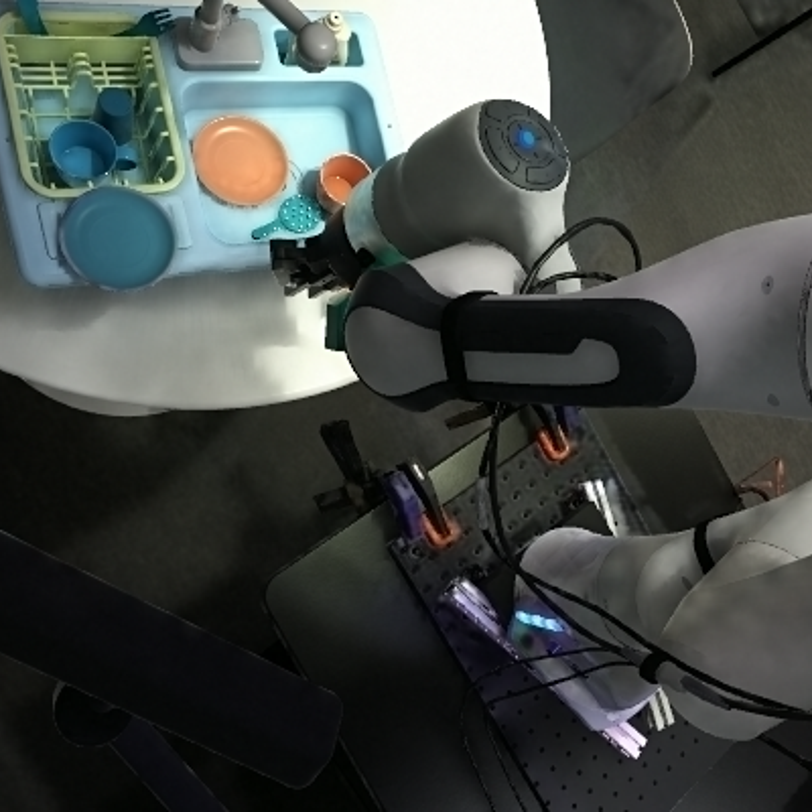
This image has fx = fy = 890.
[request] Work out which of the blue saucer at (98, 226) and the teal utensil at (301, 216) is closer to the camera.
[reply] the blue saucer
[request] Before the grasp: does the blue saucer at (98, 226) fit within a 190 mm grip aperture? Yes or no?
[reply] yes
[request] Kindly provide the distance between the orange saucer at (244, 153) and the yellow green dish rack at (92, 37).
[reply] around 176 mm
